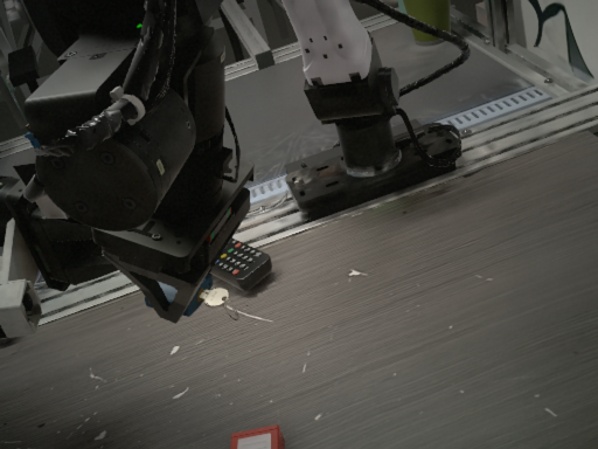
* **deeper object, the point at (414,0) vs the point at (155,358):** The point at (414,0).
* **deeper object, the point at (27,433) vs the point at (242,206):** The point at (27,433).
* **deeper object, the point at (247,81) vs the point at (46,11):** The point at (46,11).
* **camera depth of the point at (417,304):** 65.1 cm.
